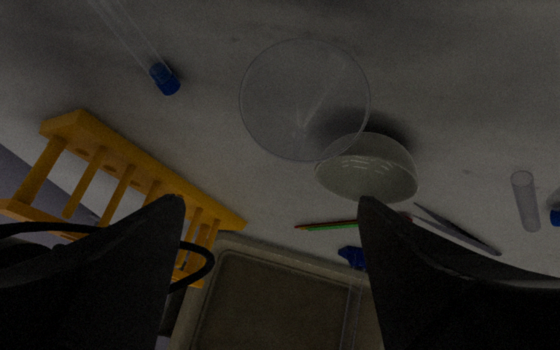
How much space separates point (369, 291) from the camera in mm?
571

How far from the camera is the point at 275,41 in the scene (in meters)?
0.178

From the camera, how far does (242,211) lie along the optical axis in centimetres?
42.6

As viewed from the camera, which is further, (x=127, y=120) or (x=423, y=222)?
(x=423, y=222)

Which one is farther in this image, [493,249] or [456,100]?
[493,249]

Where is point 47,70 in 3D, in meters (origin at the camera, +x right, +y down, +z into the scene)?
(-0.168, -0.076, 0.256)

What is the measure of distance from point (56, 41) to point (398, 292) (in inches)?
9.58

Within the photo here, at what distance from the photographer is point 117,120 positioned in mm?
298

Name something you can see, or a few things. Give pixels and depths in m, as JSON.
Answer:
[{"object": "clear graduated cylinder", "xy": [351, 311], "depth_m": 0.413}, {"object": "clear plastic funnel", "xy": [290, 82], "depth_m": 0.187}, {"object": "blue capped clear tube", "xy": [160, 75], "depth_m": 0.208}, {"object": "yellow test tube rack", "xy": [83, 134], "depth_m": 0.308}, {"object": "metal tweezers", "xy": [459, 232], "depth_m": 0.315}, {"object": "clear test tube", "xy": [527, 214], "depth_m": 0.238}]

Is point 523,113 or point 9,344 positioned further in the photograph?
point 523,113

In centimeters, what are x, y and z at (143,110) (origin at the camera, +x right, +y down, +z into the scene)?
(-10.5, -5.0, 27.2)

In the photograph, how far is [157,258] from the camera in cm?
12.3

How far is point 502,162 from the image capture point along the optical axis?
8.54 inches

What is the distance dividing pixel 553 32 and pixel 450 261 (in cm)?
11.5

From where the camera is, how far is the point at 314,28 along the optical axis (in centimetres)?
16.5

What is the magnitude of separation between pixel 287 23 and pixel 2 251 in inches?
5.65

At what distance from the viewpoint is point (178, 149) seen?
318 mm

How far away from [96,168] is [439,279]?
0.307 metres
